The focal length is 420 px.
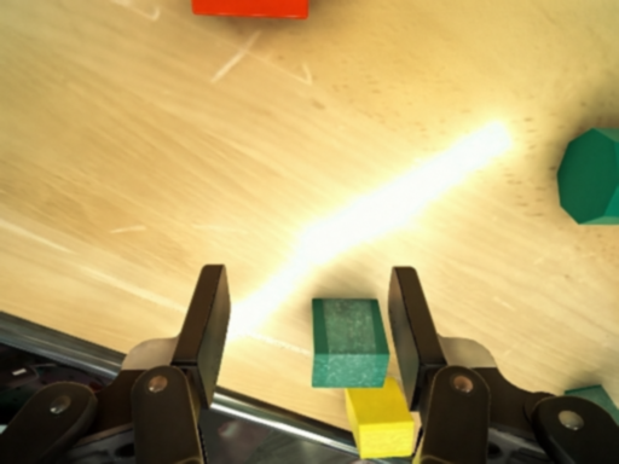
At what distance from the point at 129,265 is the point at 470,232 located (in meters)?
0.176

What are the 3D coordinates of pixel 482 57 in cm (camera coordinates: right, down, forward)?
(6.8, -6.8, 16.5)

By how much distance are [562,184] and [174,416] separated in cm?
18.3

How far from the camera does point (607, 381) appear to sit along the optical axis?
11.06 inches

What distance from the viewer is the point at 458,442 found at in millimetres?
82

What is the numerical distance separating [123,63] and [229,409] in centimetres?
26.2

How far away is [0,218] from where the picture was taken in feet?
0.668

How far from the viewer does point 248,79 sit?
16.8 cm

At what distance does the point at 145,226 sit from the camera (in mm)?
207

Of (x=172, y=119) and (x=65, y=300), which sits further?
(x=65, y=300)

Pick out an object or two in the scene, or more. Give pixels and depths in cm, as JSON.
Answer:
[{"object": "yellow block", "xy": [379, 428], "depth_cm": 25.0}]

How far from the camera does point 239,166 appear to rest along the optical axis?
19.0cm

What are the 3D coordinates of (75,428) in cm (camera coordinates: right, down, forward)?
(-4.7, 3.9, 8.5)

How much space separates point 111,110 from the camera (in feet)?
0.574

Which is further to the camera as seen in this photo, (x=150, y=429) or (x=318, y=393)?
(x=318, y=393)

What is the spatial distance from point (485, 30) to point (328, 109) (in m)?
0.066

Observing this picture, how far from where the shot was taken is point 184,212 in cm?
20.3

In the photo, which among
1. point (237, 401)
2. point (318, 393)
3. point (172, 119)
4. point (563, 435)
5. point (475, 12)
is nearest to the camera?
point (563, 435)
